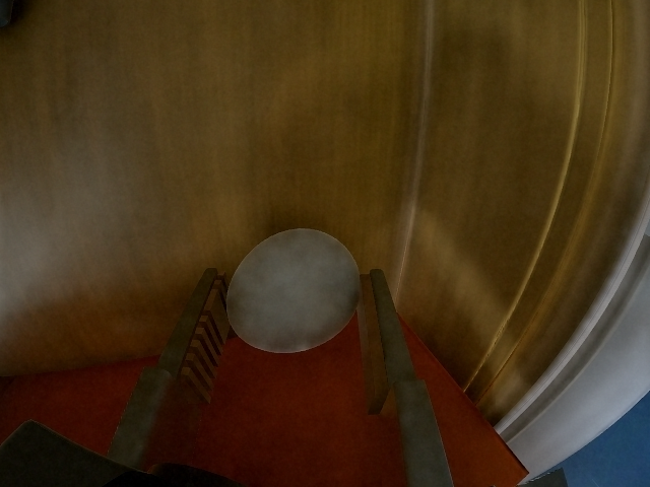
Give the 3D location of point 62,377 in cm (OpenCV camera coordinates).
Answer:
(-13.7, 7.0, 9.3)

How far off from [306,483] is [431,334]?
3.61 inches

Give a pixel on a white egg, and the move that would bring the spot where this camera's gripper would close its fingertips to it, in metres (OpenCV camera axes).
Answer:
(298,303), offset (0.003, 0.001, -0.018)

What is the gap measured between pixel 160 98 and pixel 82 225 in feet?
0.175

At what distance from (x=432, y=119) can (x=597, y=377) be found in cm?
16.4

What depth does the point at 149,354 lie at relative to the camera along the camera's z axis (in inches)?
4.54

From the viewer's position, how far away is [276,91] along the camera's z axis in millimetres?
85

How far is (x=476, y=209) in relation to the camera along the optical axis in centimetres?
9.4

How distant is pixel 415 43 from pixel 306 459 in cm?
16.0

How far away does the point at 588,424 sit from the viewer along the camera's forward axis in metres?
0.094

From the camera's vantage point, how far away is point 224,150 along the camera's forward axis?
0.088 meters

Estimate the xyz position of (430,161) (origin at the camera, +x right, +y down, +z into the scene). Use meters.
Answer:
(0.044, -0.035, 0.113)

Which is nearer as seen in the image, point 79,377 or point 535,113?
point 535,113

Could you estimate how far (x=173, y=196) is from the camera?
8.8cm

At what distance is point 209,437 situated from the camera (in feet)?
0.277

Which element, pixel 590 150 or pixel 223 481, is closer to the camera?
pixel 223 481

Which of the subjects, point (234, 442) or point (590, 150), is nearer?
point (590, 150)

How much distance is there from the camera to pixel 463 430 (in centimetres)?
8.4
